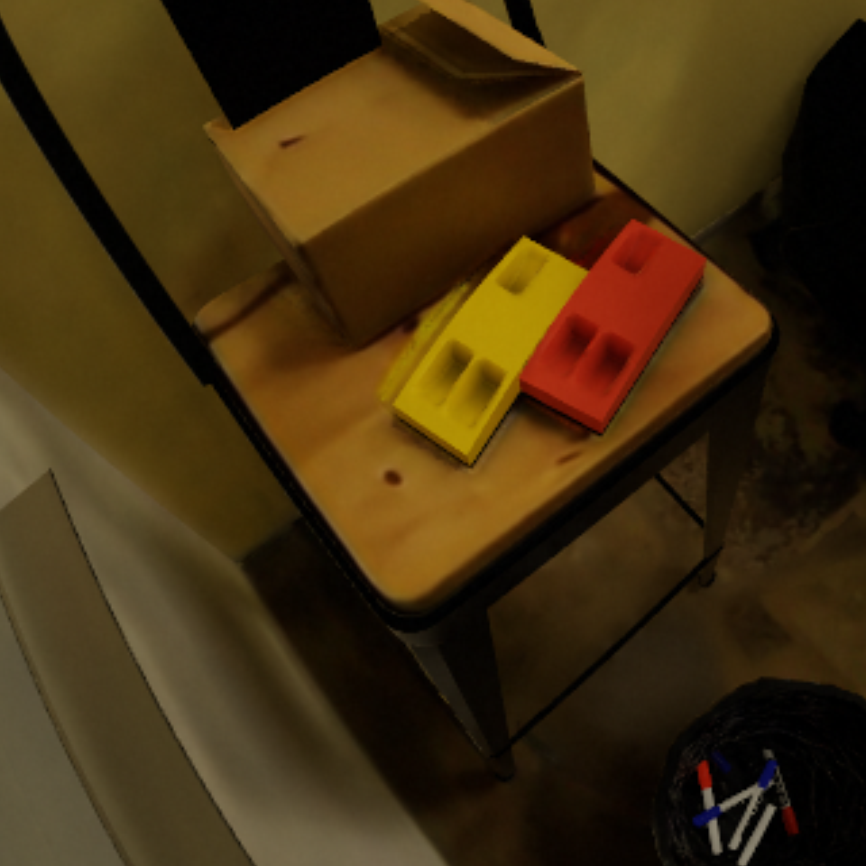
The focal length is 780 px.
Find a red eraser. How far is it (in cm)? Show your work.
Pixel: (615, 301)
Edges: (569, 297), (654, 352)
Apparent size = √((654 − 569)² + (352 − 297)²) = 101 px
Physical size ≈ 6.2 cm
Depth = focal length × physical size ÷ apparent size = 780 × 6.2 ÷ 101 = 47.9 cm
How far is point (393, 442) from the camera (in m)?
0.47
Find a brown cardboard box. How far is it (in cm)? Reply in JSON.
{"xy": [447, 87], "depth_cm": 47.6}
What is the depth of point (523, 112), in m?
0.46
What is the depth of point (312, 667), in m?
1.14
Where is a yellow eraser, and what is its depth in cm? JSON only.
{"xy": [450, 374], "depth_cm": 47.6}
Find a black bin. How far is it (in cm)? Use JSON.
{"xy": [826, 732], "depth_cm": 85.8}
